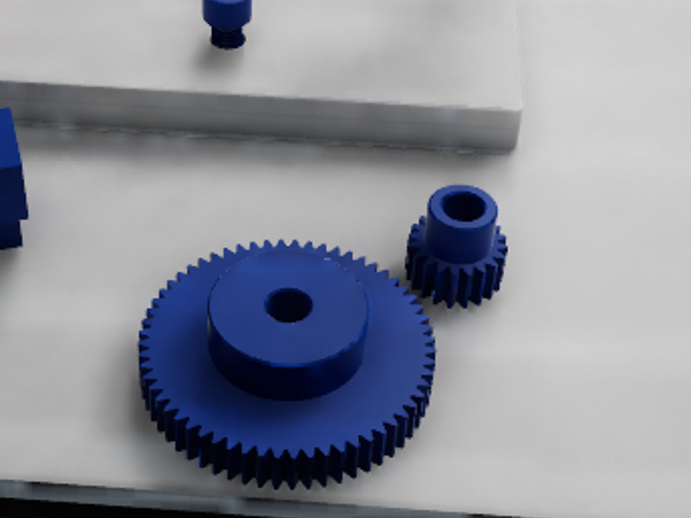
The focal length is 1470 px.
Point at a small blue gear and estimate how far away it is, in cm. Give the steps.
Pixel: (472, 267)
Opposite edges: (456, 185), (456, 301)
Apparent size = 301 − 185 = 116 px
True size ≈ 2.6 cm
Distance from the camera = focal length × true size / apparent size = 1470 × 2.6 / 116 = 32.9 cm
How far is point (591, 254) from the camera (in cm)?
34.2
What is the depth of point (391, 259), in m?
0.34
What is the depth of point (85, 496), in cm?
29.6
